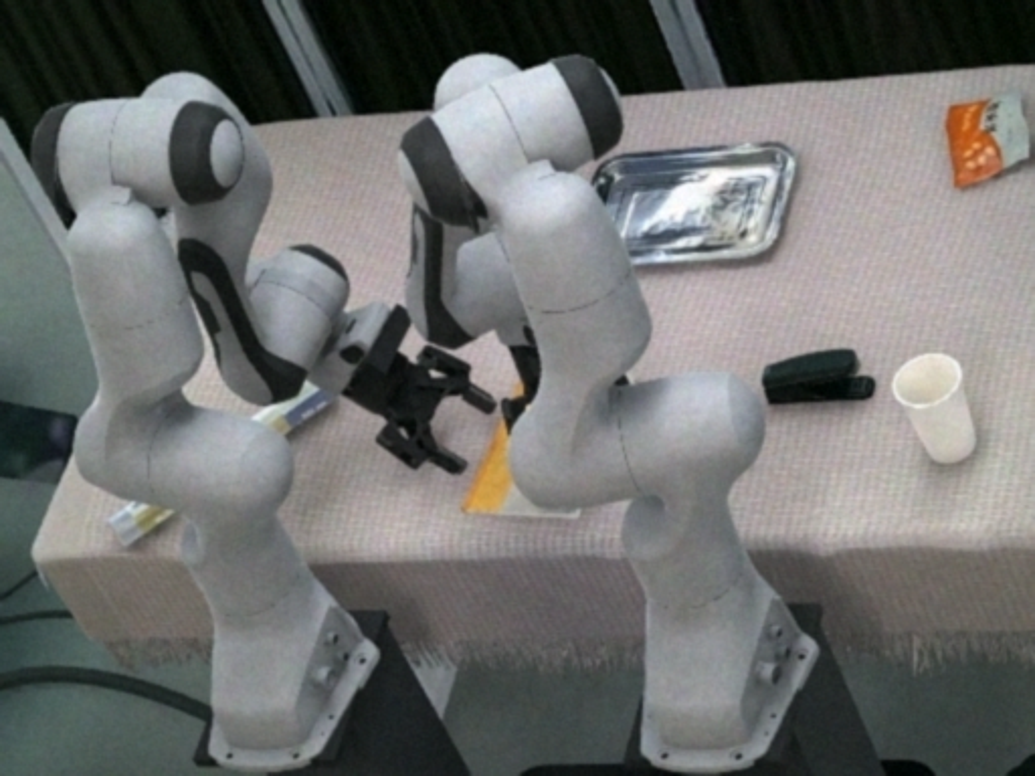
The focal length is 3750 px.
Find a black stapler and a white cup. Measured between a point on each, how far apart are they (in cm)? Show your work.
Black stapler: pixel (839, 380), depth ≈ 408.9 cm
White cup: pixel (926, 376), depth ≈ 395.3 cm
Difference across the image ≈ 8.0 cm
Depth difference = 408.9 − 395.3 = 13.6 cm
Total distance = √(difference across the image² + depth difference²) = √(8.0² + 13.6²) = 15.8 cm
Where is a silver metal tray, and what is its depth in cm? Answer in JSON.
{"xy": [686, 205], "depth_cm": 438.2}
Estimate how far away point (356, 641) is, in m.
4.047
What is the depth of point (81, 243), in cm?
368.3
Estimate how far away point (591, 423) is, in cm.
358.7
